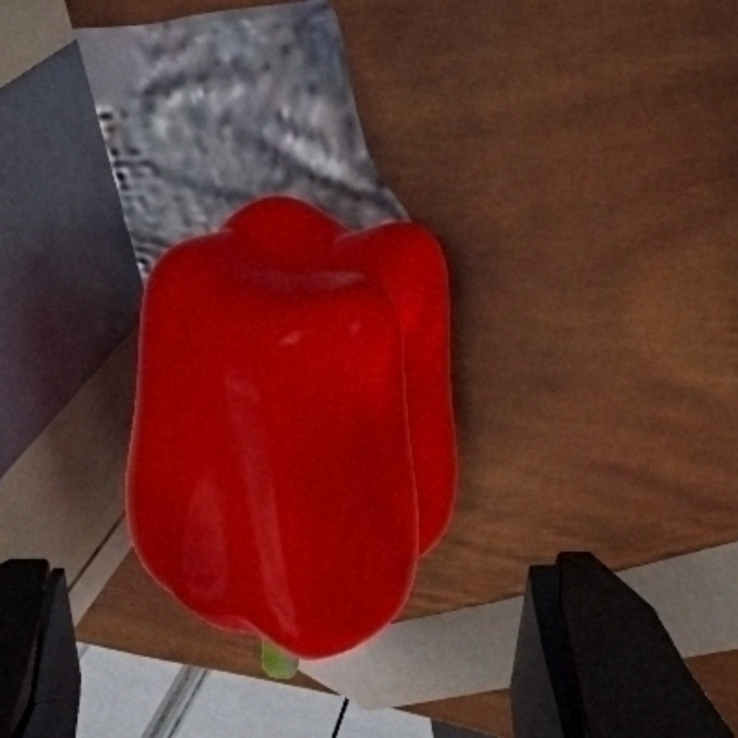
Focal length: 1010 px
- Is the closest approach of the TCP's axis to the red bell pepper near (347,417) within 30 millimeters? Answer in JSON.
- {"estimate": true}
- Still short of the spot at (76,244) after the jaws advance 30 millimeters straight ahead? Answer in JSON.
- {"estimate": true}
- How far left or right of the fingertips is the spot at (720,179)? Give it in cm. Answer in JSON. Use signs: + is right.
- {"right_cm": 5.4}
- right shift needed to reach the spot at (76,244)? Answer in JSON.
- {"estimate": false}
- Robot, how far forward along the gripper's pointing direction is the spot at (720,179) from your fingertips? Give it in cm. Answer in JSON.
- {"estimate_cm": 4.2}
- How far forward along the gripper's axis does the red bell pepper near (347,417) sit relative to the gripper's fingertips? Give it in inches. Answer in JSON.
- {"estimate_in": 0.8}
